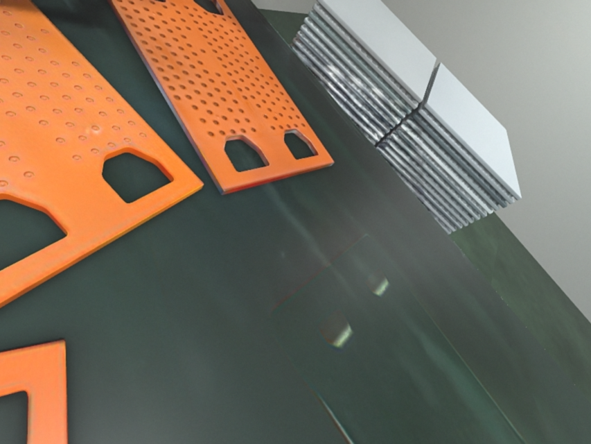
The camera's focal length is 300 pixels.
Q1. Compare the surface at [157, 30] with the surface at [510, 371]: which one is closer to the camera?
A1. Depth-wise, of the surface at [157, 30] and the surface at [510, 371], the nearer is the surface at [157, 30].

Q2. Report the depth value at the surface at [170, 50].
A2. In camera coordinates, the surface at [170, 50] has a depth of 0.438 m.

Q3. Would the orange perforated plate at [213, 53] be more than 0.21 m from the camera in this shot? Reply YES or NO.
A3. YES

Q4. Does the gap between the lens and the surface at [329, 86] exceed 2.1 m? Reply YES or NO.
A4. NO

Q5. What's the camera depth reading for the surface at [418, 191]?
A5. The z-distance from the camera to the surface at [418, 191] is 1.193 m.

